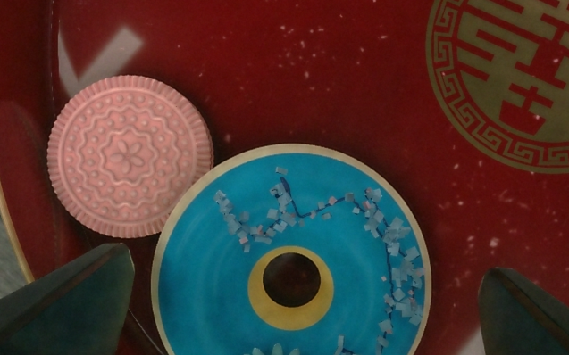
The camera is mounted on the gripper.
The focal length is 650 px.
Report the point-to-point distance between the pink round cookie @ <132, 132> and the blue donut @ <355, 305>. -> Looks like 7.4 centimeters.
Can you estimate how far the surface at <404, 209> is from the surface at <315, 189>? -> Around 2.3 centimeters.
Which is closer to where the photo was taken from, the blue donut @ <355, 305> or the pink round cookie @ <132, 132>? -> Looks like the blue donut.
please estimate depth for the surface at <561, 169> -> It's roughly 18.1 centimeters from the lens.
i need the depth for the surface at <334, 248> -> Maybe 15.1 centimeters.
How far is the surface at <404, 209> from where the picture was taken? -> Around 15.6 centimeters.
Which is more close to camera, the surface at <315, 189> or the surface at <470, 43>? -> I'd say the surface at <315, 189>.
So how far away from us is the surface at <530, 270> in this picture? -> Roughly 18.1 centimeters.
